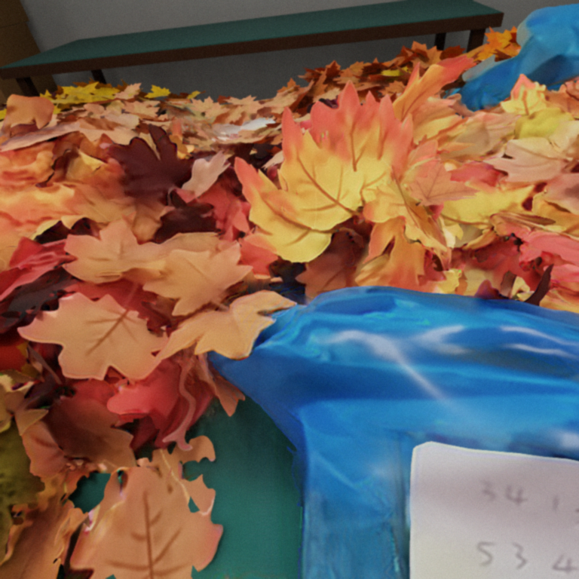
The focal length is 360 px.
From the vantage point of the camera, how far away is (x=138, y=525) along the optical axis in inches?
9.34

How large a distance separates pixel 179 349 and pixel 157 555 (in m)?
0.129

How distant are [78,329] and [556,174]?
405 mm

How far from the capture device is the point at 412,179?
323mm

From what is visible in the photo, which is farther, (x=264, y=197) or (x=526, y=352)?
(x=264, y=197)

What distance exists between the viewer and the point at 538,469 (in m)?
0.114

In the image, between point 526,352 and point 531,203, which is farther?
point 531,203

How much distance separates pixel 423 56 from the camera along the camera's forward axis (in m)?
0.728

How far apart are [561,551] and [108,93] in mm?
1091

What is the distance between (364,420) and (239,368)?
0.087 metres

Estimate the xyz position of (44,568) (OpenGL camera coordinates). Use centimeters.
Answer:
(-13.9, -15.9, -20.6)

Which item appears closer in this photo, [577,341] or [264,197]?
[577,341]

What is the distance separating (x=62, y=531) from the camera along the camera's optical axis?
219 mm

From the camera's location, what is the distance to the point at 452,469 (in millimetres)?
125

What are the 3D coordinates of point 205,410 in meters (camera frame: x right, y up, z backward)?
(-0.069, -0.099, -0.297)

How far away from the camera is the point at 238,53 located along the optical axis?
1.687 meters

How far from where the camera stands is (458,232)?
1.185 ft
